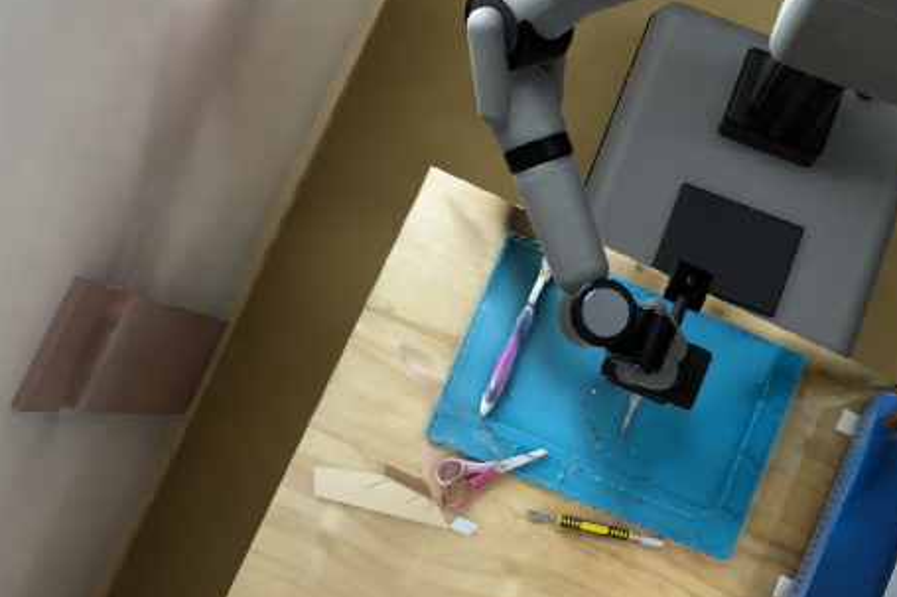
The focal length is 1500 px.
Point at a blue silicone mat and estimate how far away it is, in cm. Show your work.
Location: (667, 491)
Endpoints: (465, 334), (768, 458)
Span in the image = √((768 − 465)² + (458 − 334)²) = 327 px
Real span ≈ 36.0 cm
Depth = focal length × real span / span in the image = 1500 × 36.0 / 327 = 165.1 cm
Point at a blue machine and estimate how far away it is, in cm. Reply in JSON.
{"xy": [884, 471], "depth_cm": 156.3}
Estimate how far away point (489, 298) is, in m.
1.657
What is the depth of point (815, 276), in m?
2.290
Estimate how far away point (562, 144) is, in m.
1.396
